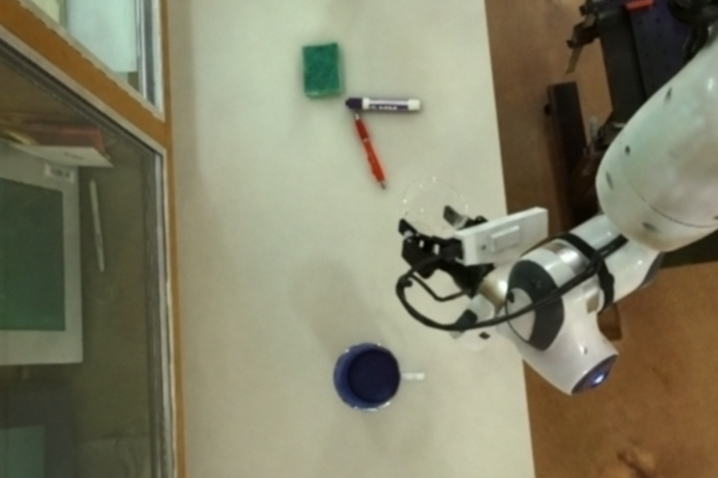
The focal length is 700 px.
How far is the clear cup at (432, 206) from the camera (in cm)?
95.7
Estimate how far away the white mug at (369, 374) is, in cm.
99.4
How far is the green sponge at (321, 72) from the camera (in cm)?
117.6
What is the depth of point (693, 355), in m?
1.81
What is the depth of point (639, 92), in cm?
104.7
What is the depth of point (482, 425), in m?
1.07
